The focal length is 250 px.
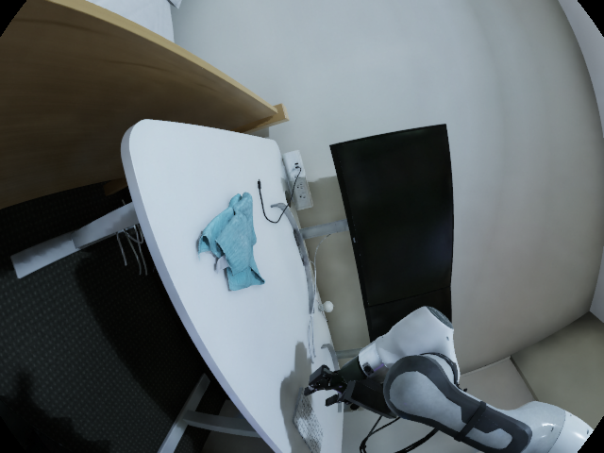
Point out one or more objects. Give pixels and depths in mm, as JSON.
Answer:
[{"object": "white power strip", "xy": [304, 192], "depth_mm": 905}, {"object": "white keyboard", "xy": [302, 416], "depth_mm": 497}, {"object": "monitor", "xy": [391, 227], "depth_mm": 746}, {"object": "teal towel", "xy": [224, 239], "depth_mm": 354}]

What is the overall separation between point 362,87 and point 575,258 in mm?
1606

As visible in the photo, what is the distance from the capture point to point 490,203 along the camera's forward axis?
0.854 metres

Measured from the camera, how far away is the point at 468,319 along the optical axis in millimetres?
1020

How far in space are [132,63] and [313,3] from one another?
3.082ft

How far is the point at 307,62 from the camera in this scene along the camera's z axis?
818 mm

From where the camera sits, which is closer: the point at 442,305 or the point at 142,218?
the point at 142,218

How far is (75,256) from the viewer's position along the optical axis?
0.752 meters

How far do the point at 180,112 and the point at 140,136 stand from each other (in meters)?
0.268

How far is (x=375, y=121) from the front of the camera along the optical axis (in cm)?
85.0

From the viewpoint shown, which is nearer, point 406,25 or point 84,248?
point 406,25

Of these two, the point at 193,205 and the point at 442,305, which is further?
the point at 442,305

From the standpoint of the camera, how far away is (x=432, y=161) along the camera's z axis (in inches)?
25.46

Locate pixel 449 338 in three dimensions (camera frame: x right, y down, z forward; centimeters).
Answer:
(25.4, 19.3, 33.9)

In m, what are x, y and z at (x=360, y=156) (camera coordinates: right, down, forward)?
(0.167, -0.199, 0.661)

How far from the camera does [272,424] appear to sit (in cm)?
36.4

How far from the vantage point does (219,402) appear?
1.400 metres

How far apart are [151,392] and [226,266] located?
3.930 ft
